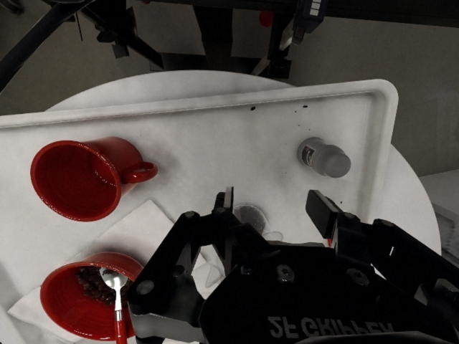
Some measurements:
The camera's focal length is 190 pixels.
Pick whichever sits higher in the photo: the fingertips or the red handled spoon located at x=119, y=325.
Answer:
the fingertips
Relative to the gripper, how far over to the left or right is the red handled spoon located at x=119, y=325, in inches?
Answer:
left: 8.3
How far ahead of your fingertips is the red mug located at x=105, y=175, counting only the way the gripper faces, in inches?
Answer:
4.1
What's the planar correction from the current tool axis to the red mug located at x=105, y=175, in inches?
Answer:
left: 8.7 / down: 0.9
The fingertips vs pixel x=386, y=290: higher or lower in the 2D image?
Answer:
higher
